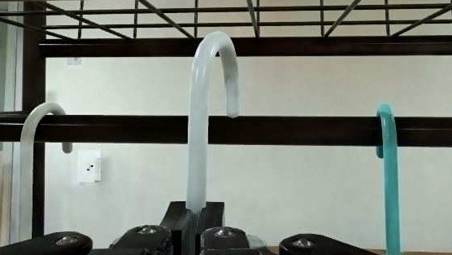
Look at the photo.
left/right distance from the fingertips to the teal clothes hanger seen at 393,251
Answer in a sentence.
Measured left/right from the fingertips, the teal clothes hanger seen at 393,251 sits 9.3 centimetres to the right.

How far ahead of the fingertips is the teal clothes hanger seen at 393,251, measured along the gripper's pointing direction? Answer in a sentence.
The along-axis distance from the fingertips to the teal clothes hanger seen at 393,251 works out to 6.6 centimetres.

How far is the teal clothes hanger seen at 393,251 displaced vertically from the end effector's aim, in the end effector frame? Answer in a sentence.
In the eye-in-hand camera, the up/down gap between the gripper's aim and the teal clothes hanger seen at 393,251 is 3.0 centimetres down.

